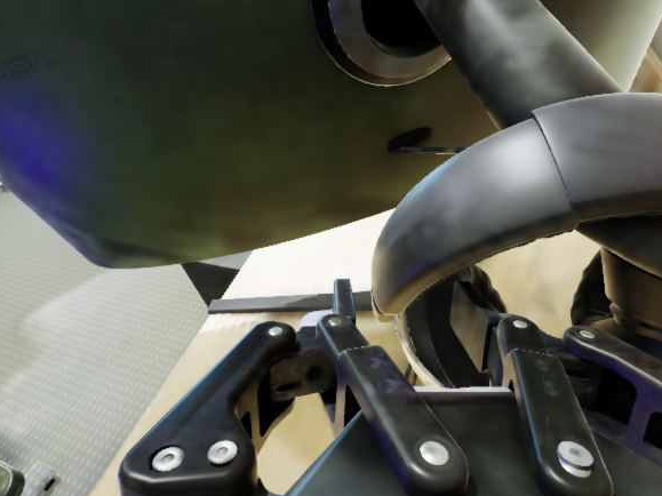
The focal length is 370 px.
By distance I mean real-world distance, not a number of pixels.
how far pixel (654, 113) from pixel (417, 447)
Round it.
12 centimetres

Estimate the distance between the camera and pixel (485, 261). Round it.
48 centimetres

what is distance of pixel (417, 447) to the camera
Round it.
7 centimetres

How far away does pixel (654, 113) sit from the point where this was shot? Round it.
11 centimetres

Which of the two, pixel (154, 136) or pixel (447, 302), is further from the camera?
pixel (154, 136)

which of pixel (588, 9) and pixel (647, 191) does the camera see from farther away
pixel (588, 9)

